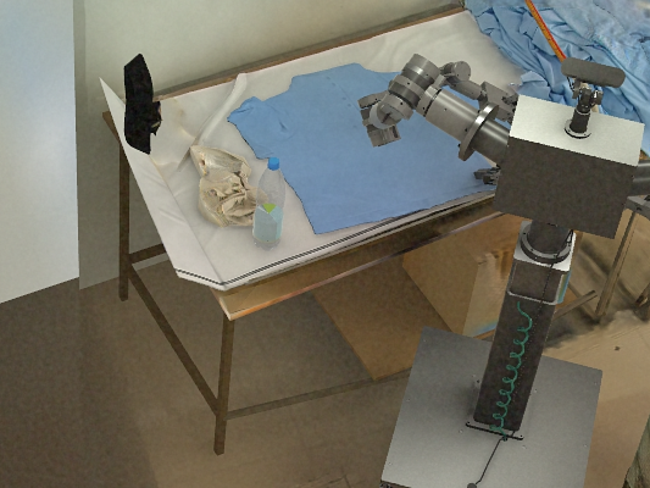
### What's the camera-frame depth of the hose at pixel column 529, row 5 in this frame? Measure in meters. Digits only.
4.87

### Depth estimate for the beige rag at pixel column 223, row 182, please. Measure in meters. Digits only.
4.67

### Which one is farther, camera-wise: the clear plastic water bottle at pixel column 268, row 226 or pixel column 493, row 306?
pixel column 493, row 306

